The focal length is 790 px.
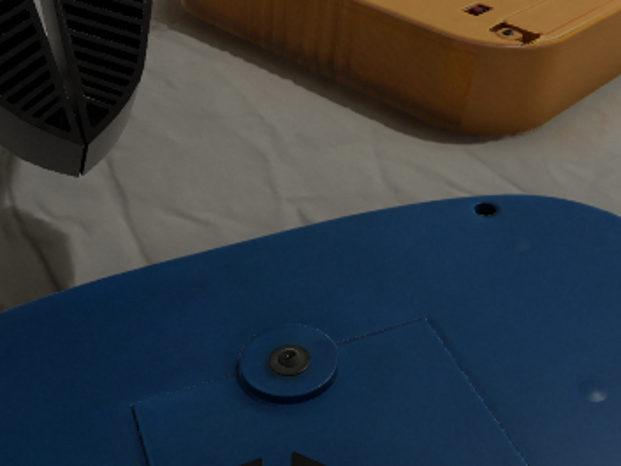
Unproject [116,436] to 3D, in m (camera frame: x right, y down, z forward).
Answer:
(-0.032, 0.034, 0.128)

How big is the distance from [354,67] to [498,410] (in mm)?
182

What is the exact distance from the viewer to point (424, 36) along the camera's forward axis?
26.2 cm

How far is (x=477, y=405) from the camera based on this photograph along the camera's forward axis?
0.130 meters

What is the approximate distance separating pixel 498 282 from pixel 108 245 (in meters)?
0.114

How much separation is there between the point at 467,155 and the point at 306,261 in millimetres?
114

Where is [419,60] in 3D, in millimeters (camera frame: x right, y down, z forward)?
(36, -56, 267)

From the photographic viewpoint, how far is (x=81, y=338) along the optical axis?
0.481 feet

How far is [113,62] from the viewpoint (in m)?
0.168

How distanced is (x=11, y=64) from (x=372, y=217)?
79 mm

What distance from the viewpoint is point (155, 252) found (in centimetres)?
21.7

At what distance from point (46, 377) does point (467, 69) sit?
0.563 feet

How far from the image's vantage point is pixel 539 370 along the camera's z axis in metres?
0.136

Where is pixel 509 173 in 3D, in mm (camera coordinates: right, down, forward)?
(63, -18, 251)

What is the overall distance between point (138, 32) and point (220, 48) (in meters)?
0.147

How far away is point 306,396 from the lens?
0.430 ft

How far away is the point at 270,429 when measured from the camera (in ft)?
0.417

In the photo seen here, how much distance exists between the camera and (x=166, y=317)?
15.0 centimetres
